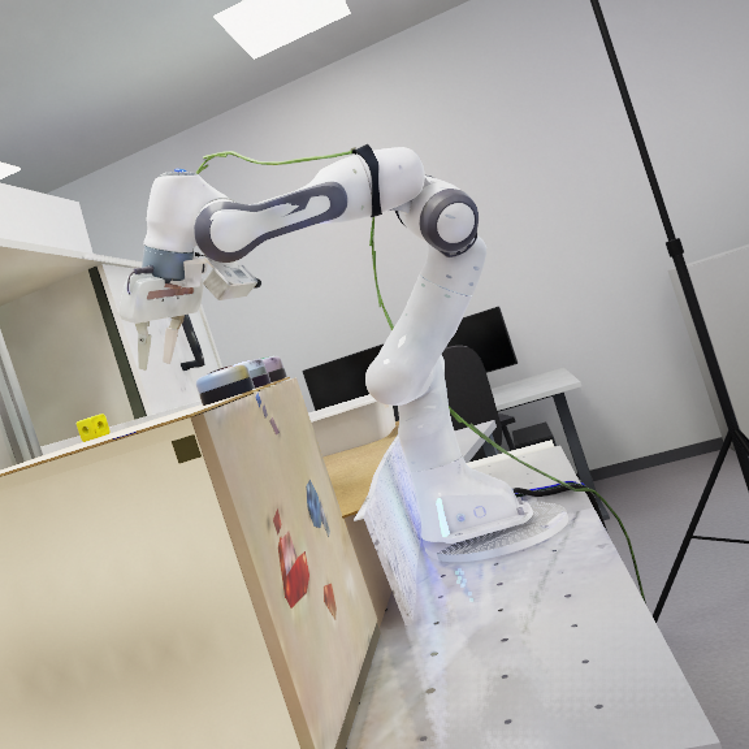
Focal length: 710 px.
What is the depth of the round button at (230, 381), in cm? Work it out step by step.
Real span ≈ 6.8 cm
Endpoints: (199, 392), (250, 375)
Span in pixels = sqrt((250 - 199)^2 + (392 - 375)^2) = 54 px
Depth = focal length * real span / span in pixels = 710 * 6.8 / 54 = 89.4 cm
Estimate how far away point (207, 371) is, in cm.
204.5
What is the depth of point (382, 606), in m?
1.192
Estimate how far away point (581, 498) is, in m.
1.445
